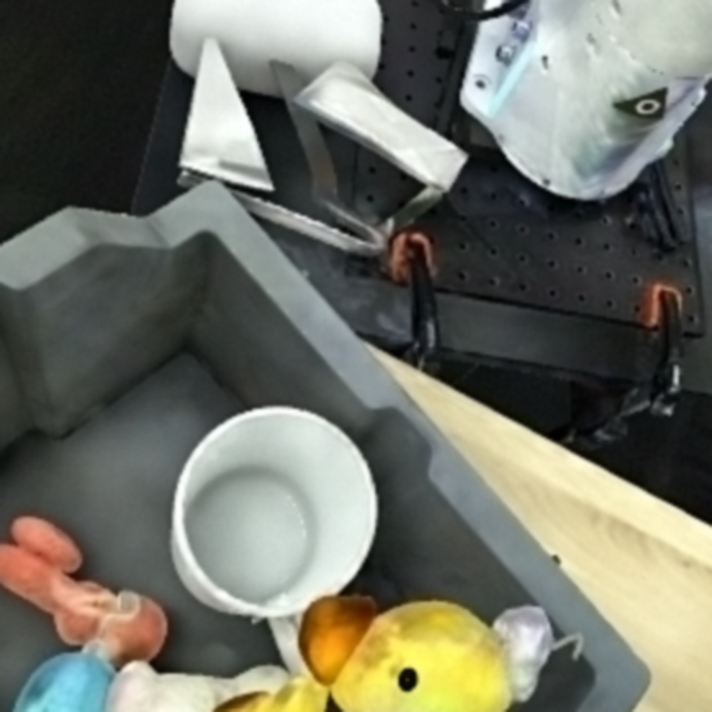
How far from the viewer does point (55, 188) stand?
1406mm

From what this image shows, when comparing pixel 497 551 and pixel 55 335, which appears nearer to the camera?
pixel 55 335

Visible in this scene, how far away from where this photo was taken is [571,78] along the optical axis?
567 millimetres

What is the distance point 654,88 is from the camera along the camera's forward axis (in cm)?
53.8

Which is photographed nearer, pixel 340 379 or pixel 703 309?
pixel 340 379

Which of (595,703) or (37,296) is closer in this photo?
(37,296)

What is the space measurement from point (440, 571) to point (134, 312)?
175 mm

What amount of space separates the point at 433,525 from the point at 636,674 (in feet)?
0.32

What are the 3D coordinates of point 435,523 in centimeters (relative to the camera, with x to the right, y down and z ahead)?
(3.4, 6.9, 36.7)

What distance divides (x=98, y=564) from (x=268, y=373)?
0.11 m

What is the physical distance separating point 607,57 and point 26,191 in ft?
3.62

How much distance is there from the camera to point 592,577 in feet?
1.59

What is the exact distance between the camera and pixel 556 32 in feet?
1.87

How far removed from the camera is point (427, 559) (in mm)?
395

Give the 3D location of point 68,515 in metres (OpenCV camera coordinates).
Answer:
(-0.130, 0.071, 0.414)

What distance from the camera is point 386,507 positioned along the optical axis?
0.39 meters

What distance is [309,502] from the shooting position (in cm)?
43.2
